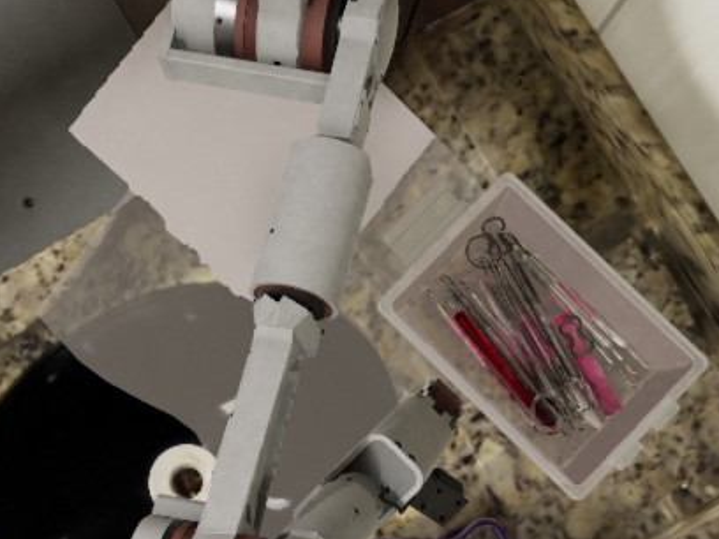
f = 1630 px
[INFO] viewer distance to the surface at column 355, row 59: 0.97 meters
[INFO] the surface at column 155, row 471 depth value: 1.30 meters
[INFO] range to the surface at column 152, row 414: 1.30 meters
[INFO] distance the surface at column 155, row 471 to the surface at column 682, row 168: 0.48 meters
